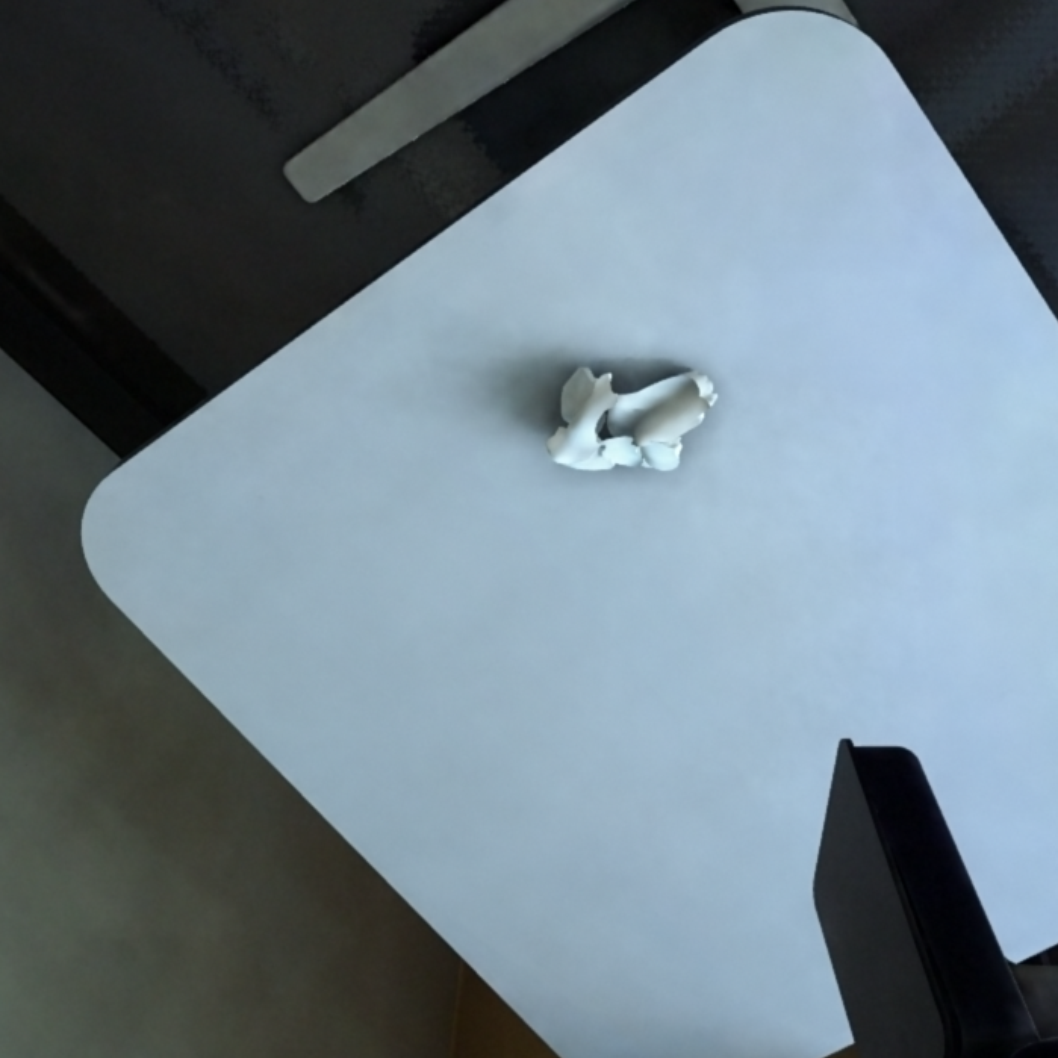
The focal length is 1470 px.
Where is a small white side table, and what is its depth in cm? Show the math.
Pixel: (426, 651)
Endpoints: (316, 808), (1048, 305)
Apparent size = √((1048 − 316)² + (808 − 305)²) = 888 px
Actual size ≈ 35.3 cm
Distance = focal length × actual size ÷ apparent size = 1470 × 35.3 ÷ 888 = 58.4 cm
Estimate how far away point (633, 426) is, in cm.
52.6
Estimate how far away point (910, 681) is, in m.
0.584
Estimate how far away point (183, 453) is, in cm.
56.9
